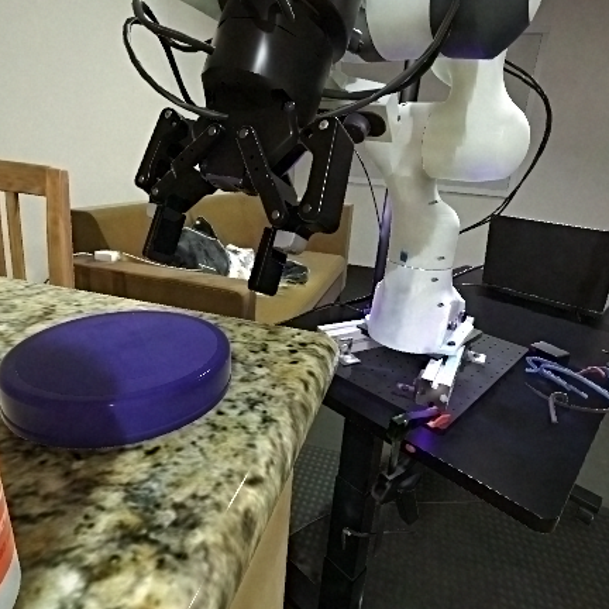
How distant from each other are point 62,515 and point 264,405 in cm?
9.8

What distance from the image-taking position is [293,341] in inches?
11.66

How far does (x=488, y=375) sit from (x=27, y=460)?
703mm

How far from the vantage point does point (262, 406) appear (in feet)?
0.716

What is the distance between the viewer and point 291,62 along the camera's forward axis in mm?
228

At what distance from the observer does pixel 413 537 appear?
1.267m

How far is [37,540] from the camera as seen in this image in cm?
13.9

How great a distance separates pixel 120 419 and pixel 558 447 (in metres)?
0.597

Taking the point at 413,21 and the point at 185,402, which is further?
the point at 413,21

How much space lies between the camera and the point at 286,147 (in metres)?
0.234

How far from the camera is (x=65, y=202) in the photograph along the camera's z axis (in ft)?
2.823

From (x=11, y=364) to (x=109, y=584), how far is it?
0.409 ft

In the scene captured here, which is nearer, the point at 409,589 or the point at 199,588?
the point at 199,588

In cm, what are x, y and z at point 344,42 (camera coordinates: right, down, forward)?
(2.6, -16.8, 25.7)

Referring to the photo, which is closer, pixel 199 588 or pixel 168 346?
pixel 199 588

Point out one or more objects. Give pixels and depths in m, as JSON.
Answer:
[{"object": "wooden chair", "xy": [16, 182], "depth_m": 0.858}, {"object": "black screen", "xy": [563, 278], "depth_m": 1.115}]

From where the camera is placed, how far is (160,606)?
0.399 ft

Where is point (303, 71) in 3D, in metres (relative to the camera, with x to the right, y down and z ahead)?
(0.000, -0.136, 0.233)
